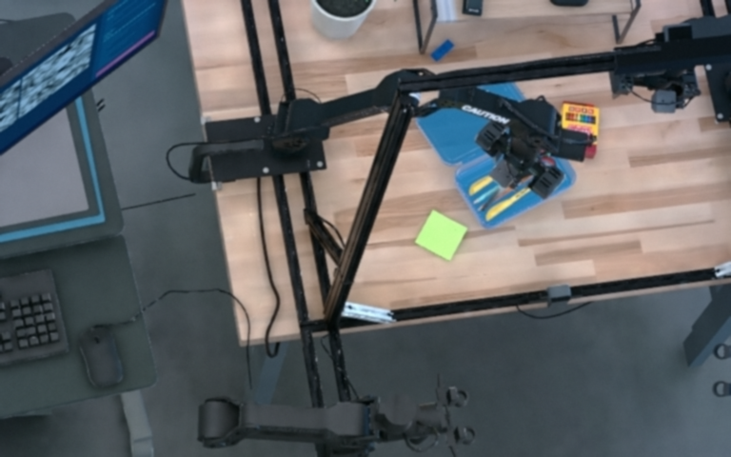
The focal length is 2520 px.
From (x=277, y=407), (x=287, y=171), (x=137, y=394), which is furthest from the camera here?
(x=137, y=394)

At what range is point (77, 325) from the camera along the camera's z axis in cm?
461.4

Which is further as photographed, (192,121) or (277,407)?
(192,121)

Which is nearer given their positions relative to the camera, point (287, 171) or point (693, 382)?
point (287, 171)

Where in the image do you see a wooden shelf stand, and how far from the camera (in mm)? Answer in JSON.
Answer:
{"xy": [493, 9], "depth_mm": 4850}

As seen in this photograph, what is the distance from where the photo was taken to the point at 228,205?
4.80 m

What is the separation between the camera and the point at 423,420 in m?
4.46

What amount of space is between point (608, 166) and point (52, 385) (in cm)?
117.4

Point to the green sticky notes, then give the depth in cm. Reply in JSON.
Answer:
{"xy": [441, 238], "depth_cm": 482.4}

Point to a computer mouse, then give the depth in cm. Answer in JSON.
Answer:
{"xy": [105, 359], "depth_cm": 456.1}

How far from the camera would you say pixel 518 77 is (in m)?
3.77

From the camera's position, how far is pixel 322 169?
4826 mm

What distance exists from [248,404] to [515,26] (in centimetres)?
104.7

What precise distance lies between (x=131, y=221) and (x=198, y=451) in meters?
0.55

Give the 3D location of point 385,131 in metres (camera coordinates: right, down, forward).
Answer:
(0.030, -0.149, 3.899)

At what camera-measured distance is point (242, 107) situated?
487.6 centimetres

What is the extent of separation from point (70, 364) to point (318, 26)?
0.85 meters

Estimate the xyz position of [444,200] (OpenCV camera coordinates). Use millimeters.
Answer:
(151, -54, 4859)

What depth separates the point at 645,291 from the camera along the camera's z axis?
4.87 meters

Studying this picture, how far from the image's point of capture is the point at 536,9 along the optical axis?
486.2cm
